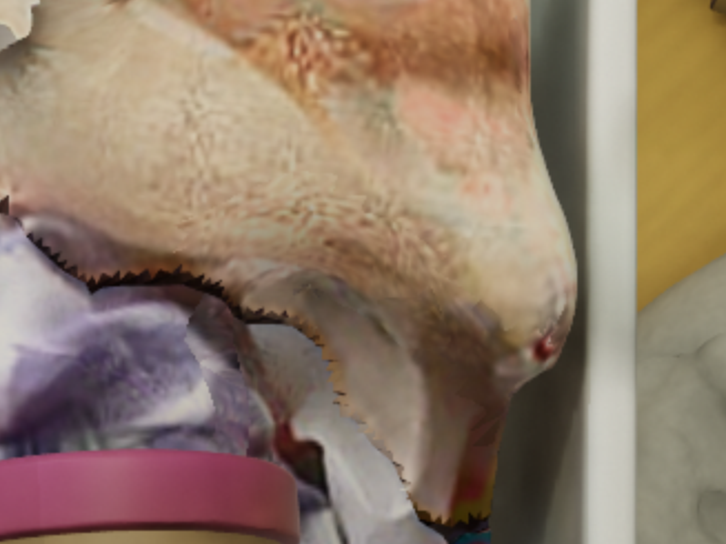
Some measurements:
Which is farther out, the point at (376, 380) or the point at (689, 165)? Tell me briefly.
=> I'd go with the point at (689, 165).
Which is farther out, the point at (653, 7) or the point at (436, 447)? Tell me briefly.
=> I'd go with the point at (653, 7).
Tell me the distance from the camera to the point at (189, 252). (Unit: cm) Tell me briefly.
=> It's 20.4 cm away.
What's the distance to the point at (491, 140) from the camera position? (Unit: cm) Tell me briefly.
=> Around 20.4 cm.
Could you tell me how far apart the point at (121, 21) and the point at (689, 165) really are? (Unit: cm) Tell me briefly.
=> They're about 22.4 cm apart.
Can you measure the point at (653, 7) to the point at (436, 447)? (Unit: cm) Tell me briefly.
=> Around 23.2 cm, point to point.
